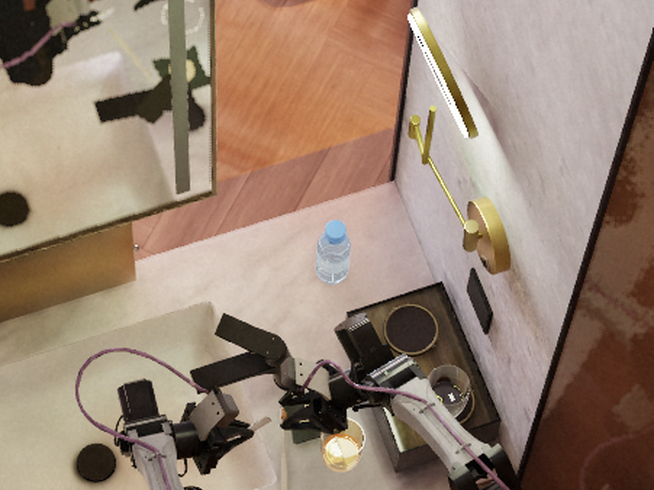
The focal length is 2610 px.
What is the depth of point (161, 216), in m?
5.41
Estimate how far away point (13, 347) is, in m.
4.43
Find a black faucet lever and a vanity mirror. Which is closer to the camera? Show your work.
Black faucet lever: at (244, 335), depth ≈ 424.8 cm
Vanity mirror: at (76, 102), depth ≈ 383.4 cm
Comparison: 383.4 < 424.8
Closer to the camera: vanity mirror
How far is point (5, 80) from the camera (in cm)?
370.5
